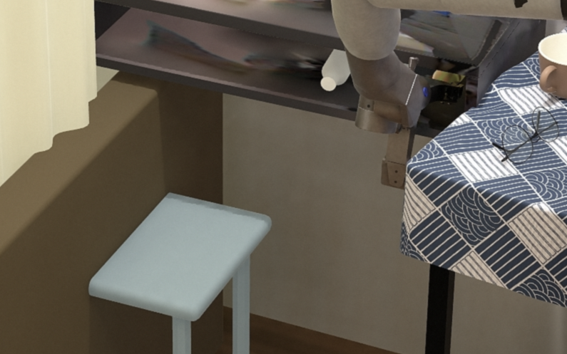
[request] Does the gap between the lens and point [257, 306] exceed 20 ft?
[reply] Nope
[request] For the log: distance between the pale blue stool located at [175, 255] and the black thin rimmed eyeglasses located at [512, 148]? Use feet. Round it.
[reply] 2 ft
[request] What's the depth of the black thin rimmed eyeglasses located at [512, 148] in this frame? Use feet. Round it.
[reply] 10 ft
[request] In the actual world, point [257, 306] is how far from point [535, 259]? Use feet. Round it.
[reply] 4 ft
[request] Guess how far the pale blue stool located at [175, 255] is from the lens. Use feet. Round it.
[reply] 12 ft
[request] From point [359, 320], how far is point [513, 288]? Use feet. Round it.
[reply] 3 ft
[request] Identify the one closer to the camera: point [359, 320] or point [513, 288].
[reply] Point [513, 288]
